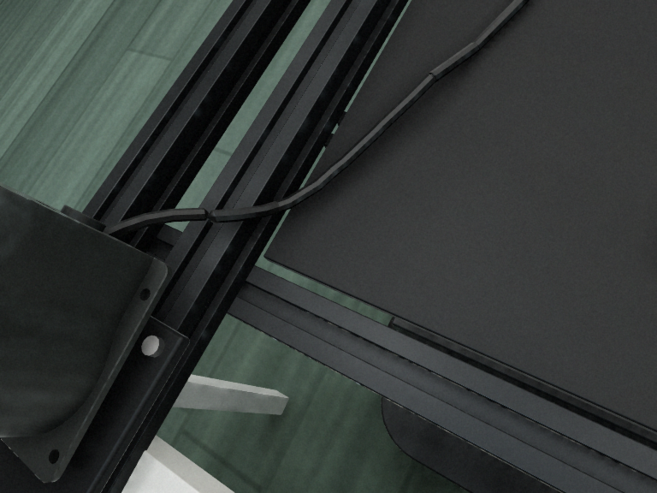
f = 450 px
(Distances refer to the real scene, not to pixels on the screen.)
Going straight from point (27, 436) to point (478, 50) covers 11.3 inches.
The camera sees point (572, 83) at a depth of 9.2 inches.
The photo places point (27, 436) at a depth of 7.1 inches.
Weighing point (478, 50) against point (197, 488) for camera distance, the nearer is point (197, 488).
